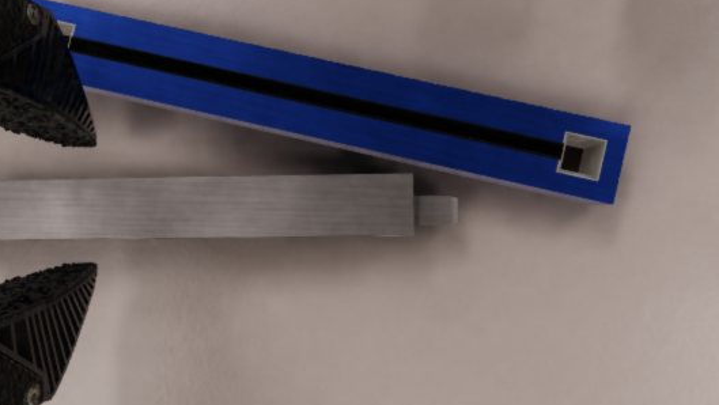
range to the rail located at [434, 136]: 8 in
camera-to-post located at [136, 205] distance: 7 in
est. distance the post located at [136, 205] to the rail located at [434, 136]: 4 in
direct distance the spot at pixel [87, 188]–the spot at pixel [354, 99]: 4 in
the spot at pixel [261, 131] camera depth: 8 in
